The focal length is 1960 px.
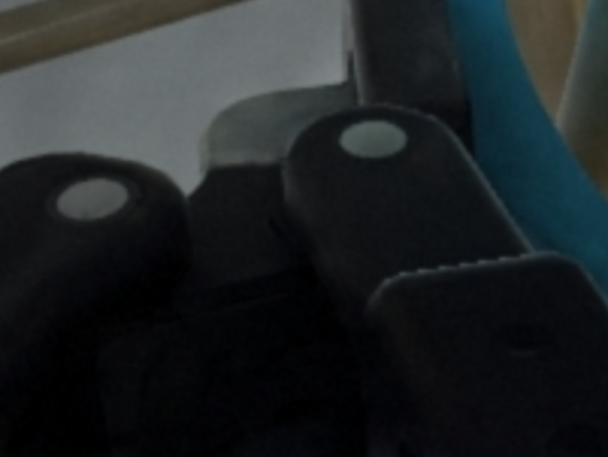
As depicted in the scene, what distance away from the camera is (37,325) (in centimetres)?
10.9

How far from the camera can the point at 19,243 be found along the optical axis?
0.116 meters

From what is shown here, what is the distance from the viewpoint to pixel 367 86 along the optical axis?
0.139 metres

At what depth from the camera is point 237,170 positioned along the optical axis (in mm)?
134

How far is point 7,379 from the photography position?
0.106 meters

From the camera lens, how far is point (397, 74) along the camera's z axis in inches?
5.46

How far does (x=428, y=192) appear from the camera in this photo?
119mm

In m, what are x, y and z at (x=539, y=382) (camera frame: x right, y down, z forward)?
(0.011, 0.007, 0.095)

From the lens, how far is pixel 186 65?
482 mm

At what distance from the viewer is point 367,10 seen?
0.148 metres

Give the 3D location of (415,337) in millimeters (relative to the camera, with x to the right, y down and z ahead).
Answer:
(6, 5, 99)
